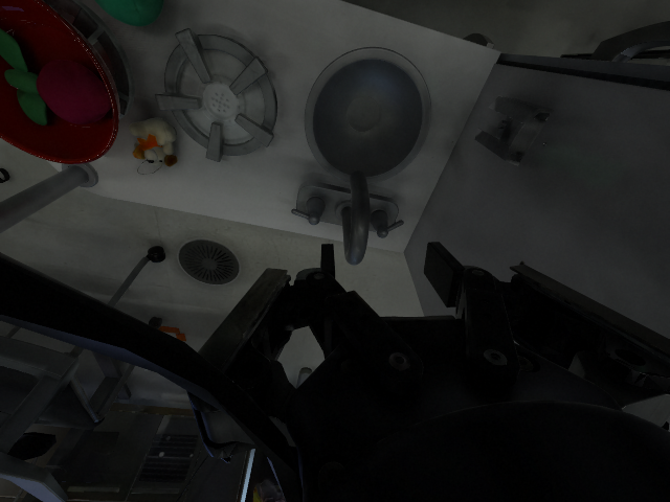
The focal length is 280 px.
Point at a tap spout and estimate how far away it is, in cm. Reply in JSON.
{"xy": [359, 225], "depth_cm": 27.0}
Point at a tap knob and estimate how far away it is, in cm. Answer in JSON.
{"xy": [382, 226], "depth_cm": 39.6}
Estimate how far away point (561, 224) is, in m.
0.20
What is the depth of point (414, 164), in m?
0.40
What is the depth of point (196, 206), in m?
0.44
